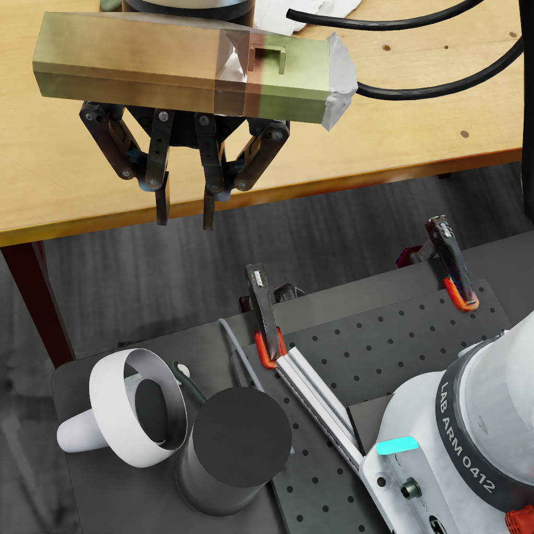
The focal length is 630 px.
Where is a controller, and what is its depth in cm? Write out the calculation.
Pixel: (161, 400)
Endpoints: (117, 454), (140, 348)
Apparent size = sqrt((140 - 117)^2 + (454 - 348)^2) = 108 px
Physical size: about 8.9 cm
Distance from the camera = focal length * physical size / apparent size = 630 * 8.9 / 108 = 51.9 cm
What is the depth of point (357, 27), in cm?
34.8
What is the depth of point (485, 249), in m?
0.740
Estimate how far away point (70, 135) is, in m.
0.571
